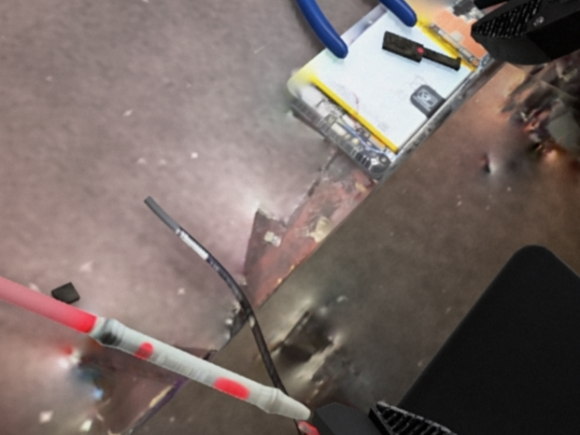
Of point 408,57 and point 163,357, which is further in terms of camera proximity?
point 408,57

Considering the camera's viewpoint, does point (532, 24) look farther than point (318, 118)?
No

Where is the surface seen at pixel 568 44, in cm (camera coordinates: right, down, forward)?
(15.3, -9.5, 50.8)

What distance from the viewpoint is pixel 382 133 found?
0.547 m

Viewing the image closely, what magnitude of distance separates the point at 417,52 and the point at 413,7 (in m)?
0.042

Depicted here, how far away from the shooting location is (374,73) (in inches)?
22.36

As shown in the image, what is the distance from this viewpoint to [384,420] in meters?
0.343

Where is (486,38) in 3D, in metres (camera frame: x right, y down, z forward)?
(0.112, -0.102, 0.533)

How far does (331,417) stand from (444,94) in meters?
0.283

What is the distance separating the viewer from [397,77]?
572 mm

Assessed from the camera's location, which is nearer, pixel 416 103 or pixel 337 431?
pixel 337 431

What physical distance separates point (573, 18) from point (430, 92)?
10.9 cm

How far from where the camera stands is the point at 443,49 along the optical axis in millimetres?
596

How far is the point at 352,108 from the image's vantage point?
549 mm

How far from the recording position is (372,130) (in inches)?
21.49

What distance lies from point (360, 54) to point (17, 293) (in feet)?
0.843

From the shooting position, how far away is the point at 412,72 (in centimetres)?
57.8
